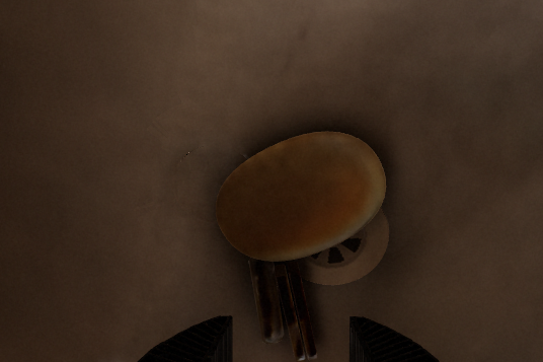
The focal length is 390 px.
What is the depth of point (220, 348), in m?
0.151
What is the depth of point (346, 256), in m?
0.195
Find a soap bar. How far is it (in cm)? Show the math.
Location: (285, 182)
Edges: (222, 230), (380, 162)
Size in the image = √((380 - 222)² + (230 - 162)²) = 172 px
True size ≈ 7.7 cm
Distance = focal length × true size / size in the image = 390 × 7.7 / 172 = 17.5 cm
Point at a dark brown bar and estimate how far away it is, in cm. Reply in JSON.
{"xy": [262, 272], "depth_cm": 18.8}
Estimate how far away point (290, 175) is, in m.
0.162
